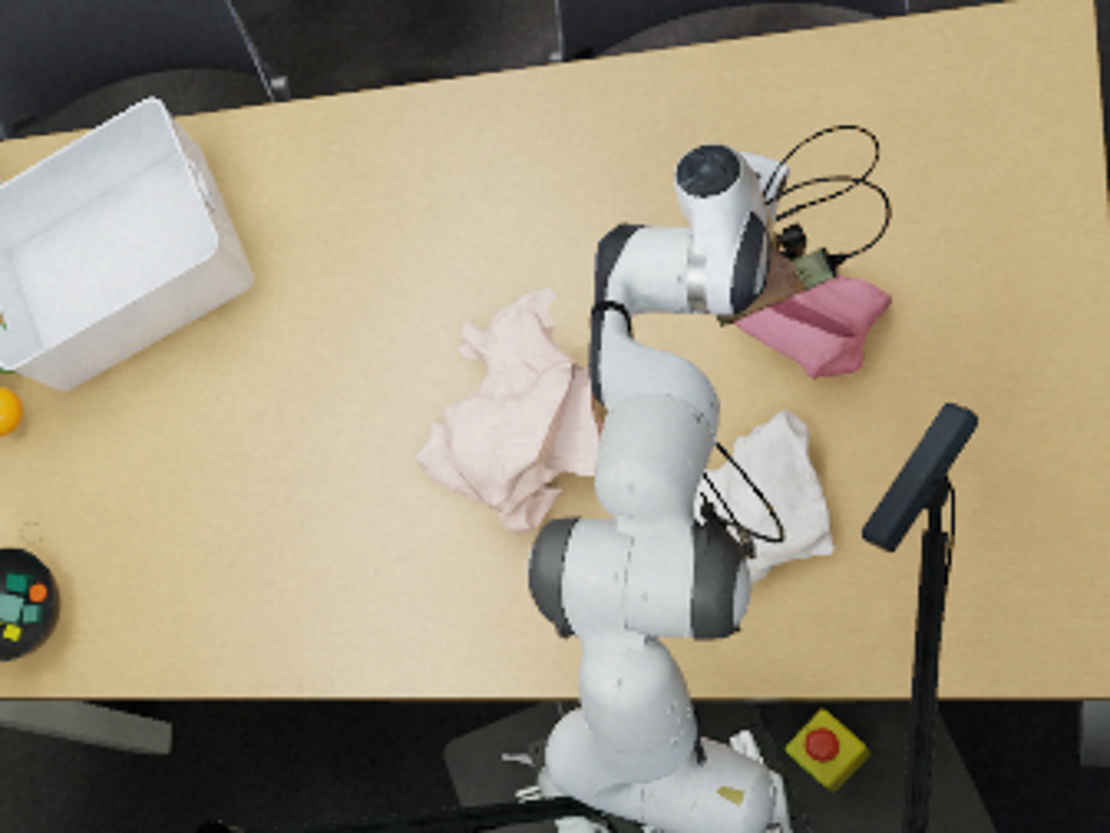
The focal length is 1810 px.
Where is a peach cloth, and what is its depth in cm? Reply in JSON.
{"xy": [490, 424], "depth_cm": 240.6}
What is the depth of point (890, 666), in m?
2.23
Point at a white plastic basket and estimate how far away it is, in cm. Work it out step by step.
Position in the image: (127, 239)
Opposite edges: (44, 159), (148, 344)
Apparent span = sqrt((148 - 44)^2 + (344 - 159)^2) = 212 px
Real span ≈ 32.0 cm
Depth = focal length * real span / apparent span = 1810 * 32.0 / 212 = 273.2 cm
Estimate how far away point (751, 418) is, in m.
2.37
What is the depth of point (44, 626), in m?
2.70
